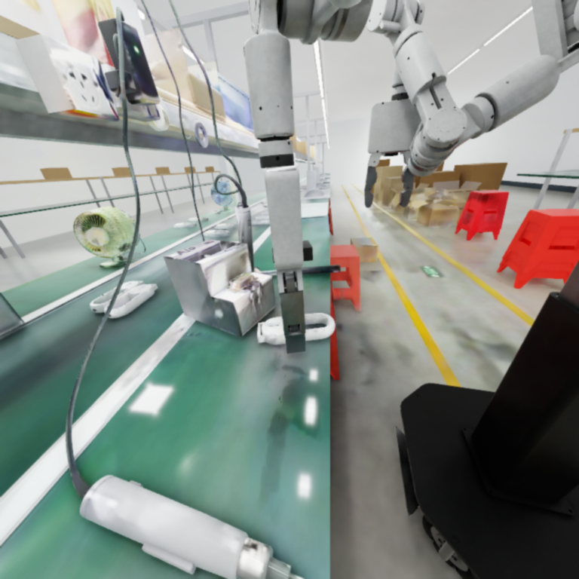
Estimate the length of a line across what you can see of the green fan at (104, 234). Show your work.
Physical span ≈ 23.8 cm
Edges: (104, 206), (104, 267)
Span in the image = 267 − 206 = 61 px
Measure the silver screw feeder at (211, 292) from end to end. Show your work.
Physical span ≈ 20.8 cm
Edges: (180, 304), (264, 273)
Span in the image = √((264 − 180)² + (304 − 273)²) = 90 px
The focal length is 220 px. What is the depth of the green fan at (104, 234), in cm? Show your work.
Depth = focal length × physical span / span in the image = 220 × 23.8 / 61 = 85.8 cm
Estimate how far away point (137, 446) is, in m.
0.286
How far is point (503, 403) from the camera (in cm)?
55.9
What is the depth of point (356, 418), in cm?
104.0
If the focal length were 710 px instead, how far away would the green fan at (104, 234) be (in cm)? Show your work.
Depth = focal length × physical span / span in the image = 710 × 23.8 / 61 = 277.0 cm
